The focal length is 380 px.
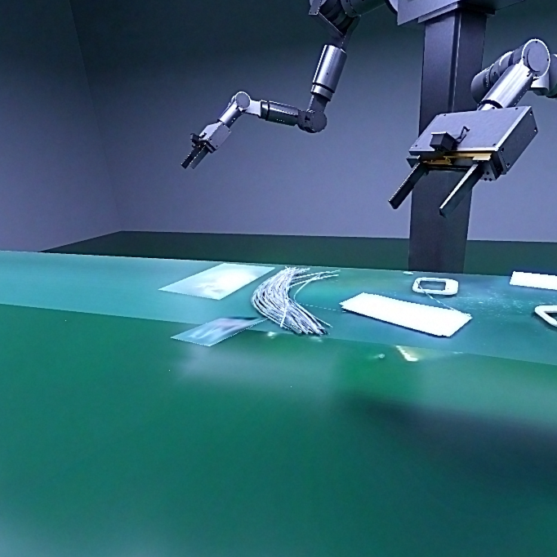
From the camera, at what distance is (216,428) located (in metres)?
0.428

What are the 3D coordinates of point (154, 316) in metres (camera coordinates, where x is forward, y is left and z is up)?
(0.770, 0.234, -0.078)

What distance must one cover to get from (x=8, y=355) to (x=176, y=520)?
1.590ft

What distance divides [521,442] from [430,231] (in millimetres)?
1013

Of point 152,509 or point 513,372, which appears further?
point 513,372

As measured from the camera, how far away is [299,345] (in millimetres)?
604

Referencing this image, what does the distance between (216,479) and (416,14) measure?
136.5cm

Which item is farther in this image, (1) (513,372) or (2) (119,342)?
(2) (119,342)

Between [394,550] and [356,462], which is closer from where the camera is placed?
[394,550]

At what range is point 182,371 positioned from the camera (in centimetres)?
55.8

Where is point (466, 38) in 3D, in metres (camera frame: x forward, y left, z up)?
(1.109, -0.545, 0.682)

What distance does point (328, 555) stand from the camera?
27.1 centimetres

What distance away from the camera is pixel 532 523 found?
273 mm

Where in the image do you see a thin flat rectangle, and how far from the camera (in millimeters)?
[221, 331], 671 millimeters

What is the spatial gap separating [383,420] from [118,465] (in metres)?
0.278

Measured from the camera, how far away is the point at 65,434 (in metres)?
0.446

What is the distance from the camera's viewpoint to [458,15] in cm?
108.2

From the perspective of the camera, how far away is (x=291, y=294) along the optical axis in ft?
2.735
